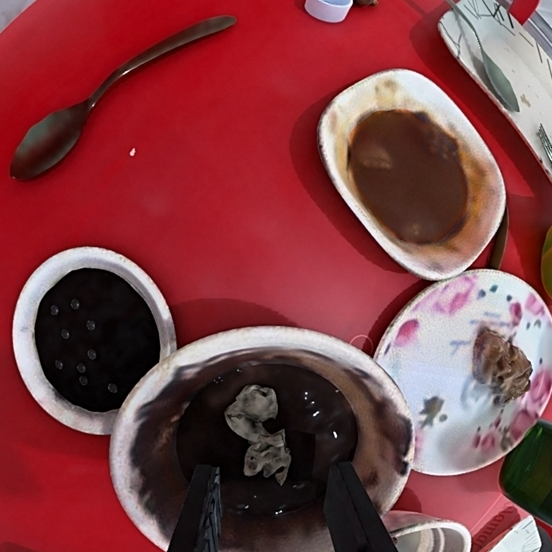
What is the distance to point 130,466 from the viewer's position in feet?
0.31

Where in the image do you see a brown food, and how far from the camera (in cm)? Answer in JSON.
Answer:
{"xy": [489, 366], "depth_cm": 15.9}

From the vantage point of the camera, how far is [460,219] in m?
0.16

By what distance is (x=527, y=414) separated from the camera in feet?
0.56

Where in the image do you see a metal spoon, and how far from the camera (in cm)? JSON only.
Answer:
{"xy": [57, 124], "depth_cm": 12.5}

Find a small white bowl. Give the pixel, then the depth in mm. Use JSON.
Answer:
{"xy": [76, 348], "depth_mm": 122}

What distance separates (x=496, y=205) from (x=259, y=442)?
19.0 cm

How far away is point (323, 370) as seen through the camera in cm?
12.7

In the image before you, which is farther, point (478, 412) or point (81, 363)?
point (478, 412)

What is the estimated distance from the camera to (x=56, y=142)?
12.6 cm

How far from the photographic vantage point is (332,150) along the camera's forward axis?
136 mm

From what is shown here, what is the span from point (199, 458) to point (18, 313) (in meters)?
0.12

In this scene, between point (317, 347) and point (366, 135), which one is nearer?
point (317, 347)

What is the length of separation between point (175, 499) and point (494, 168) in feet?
0.85

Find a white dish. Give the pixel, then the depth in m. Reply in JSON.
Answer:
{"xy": [376, 164], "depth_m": 0.148}

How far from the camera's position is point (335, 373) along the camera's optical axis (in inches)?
4.88

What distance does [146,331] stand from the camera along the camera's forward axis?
128 millimetres

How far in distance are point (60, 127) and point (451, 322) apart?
254mm

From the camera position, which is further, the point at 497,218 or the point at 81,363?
the point at 497,218

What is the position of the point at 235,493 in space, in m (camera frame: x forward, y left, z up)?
(0.122, 0.019, -0.109)

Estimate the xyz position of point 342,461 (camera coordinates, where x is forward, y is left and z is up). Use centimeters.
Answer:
(13.1, -3.6, -9.4)
